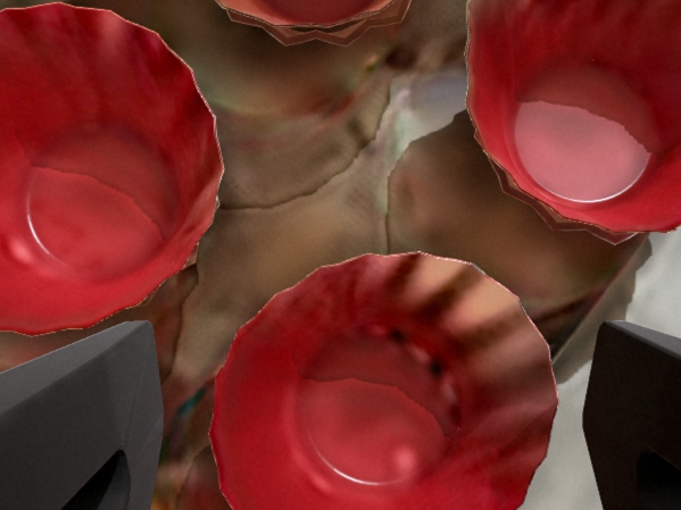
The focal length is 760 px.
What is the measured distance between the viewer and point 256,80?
0.12 metres

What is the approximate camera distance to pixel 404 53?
123mm

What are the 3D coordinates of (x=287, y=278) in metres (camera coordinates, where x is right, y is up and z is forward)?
(-0.008, -0.004, 0.117)

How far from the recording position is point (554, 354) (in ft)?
0.36

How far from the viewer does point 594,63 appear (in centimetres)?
12.1

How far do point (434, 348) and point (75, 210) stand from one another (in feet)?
0.19

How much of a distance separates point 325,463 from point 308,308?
0.03 meters

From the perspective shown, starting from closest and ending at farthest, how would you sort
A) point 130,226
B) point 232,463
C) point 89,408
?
point 89,408 → point 232,463 → point 130,226

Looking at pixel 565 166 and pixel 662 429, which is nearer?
pixel 662 429

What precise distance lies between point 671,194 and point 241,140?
65mm

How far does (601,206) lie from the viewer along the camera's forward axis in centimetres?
11.7

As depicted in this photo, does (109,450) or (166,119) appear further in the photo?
(166,119)

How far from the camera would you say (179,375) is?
11.4 centimetres

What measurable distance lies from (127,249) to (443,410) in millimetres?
53

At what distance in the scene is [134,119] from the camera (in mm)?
115

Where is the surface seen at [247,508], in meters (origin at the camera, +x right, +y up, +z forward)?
(-0.011, -0.030, 0.090)

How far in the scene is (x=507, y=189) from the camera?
0.11m
